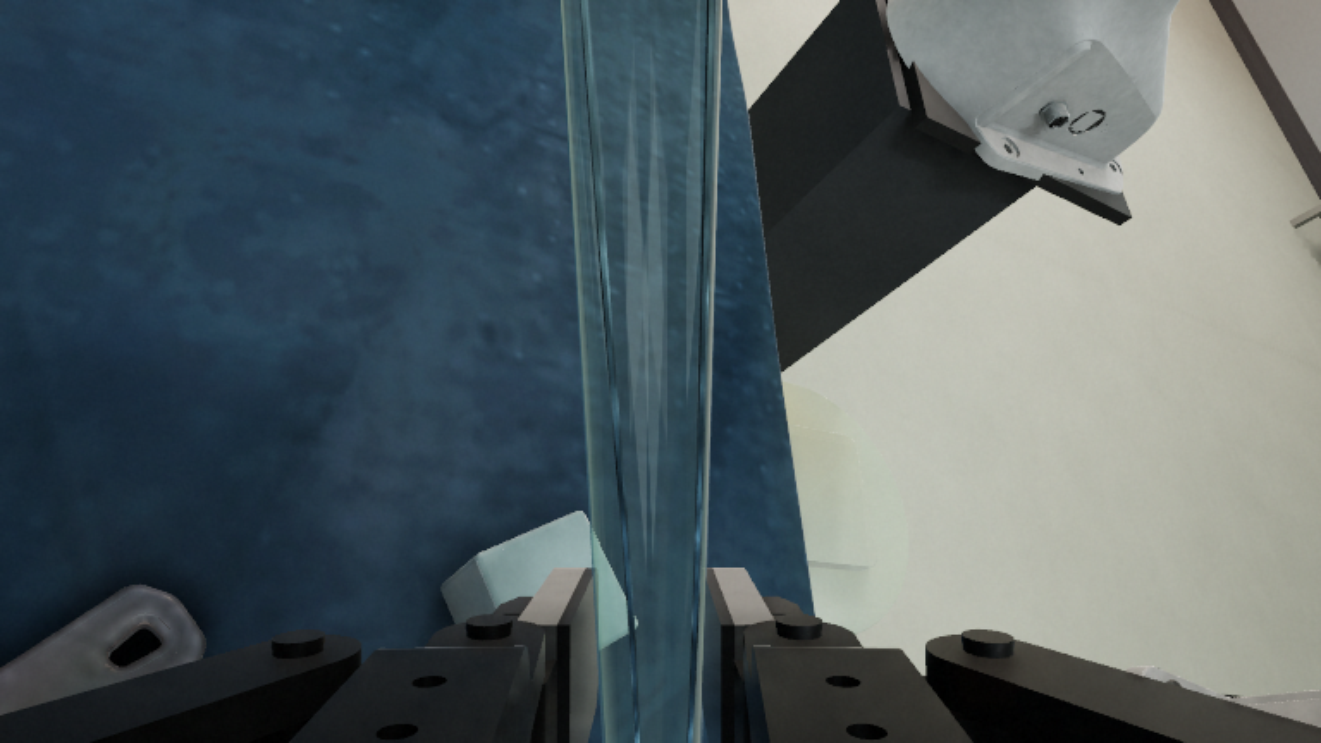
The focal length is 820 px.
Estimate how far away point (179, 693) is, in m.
0.071
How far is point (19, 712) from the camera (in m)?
0.067
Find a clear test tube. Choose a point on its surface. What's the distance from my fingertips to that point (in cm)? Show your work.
Where the fingertips would meet: pixel (648, 644), depth ≈ 12.6 cm
Clear test tube: pixel (642, 148), depth ≈ 8.6 cm
Forward = object depth − fingertip depth = 8.6 − 12.6 = -4.0 cm
Right of the fingertips ≈ 0.0 cm
Down from the fingertips ≈ -6.5 cm
Straight-line distance = √(forward² + right² + down²) = √((-4.0)² + 0.0² + (-6.5)²) = 7.6 cm
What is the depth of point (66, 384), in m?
0.220
